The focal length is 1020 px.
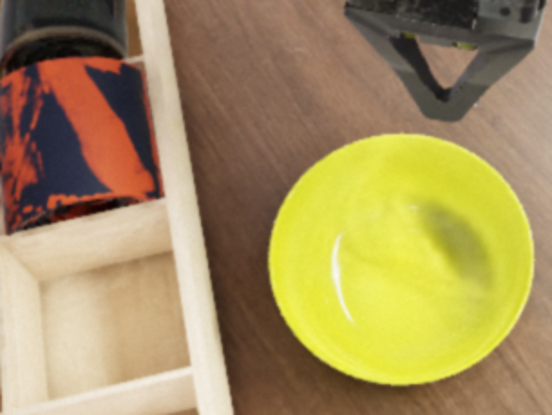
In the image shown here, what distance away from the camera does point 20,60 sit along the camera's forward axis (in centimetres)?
48.5

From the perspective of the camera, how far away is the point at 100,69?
0.452 meters

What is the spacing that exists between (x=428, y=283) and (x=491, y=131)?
88 millimetres

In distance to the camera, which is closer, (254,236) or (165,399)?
(165,399)

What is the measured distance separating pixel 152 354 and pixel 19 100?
0.416 ft

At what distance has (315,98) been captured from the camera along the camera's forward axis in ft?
1.699

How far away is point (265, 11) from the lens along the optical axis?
1.781ft

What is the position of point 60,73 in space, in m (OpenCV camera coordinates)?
(-0.092, -0.058, 0.448)

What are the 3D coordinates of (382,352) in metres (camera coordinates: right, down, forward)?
(0.047, 0.064, 0.454)

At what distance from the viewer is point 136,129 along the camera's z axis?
452 mm

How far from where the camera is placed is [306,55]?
1.735 ft

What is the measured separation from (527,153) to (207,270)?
6.49 inches

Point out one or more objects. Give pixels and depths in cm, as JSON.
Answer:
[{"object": "yellow-green bowl", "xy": [388, 250], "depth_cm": 47.4}]

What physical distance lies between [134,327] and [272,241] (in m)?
0.086

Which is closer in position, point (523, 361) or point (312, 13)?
point (523, 361)

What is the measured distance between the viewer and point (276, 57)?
53.1cm

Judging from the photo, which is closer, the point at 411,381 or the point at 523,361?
the point at 411,381

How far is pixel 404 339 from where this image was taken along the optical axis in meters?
0.457
